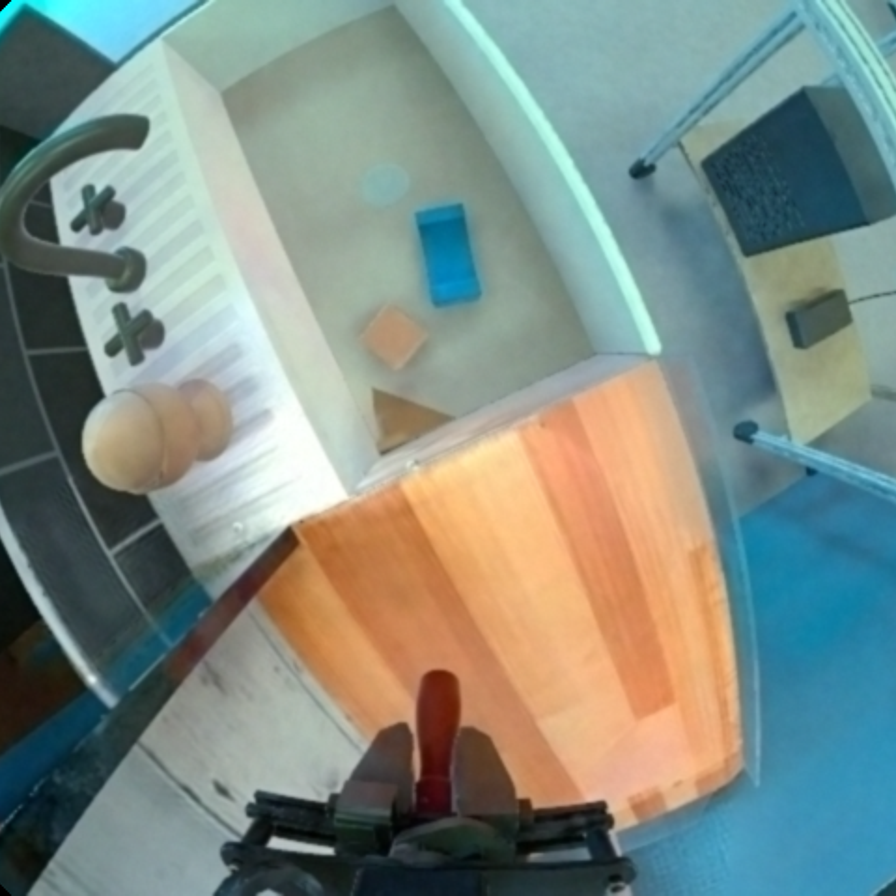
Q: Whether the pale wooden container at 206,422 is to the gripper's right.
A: no
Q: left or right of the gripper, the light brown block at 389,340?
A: From what I can see, left.
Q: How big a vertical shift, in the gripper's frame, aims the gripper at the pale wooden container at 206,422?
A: About 0.124m up.
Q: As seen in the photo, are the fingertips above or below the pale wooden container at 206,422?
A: The fingertips appear below the pale wooden container at 206,422 in the photo.
